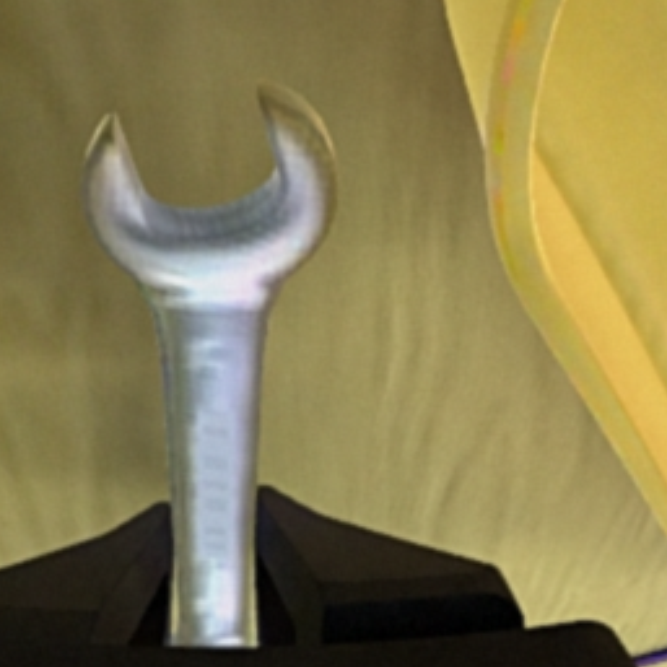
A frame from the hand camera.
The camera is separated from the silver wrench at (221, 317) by one hundred nineteen millimetres.
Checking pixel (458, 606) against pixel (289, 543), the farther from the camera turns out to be pixel (289, 543).
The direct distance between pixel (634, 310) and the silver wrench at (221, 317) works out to one hundred ten millimetres.
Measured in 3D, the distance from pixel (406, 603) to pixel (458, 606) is five millimetres.
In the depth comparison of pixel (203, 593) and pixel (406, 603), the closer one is pixel (406, 603).
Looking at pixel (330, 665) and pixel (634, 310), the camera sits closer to pixel (330, 665).
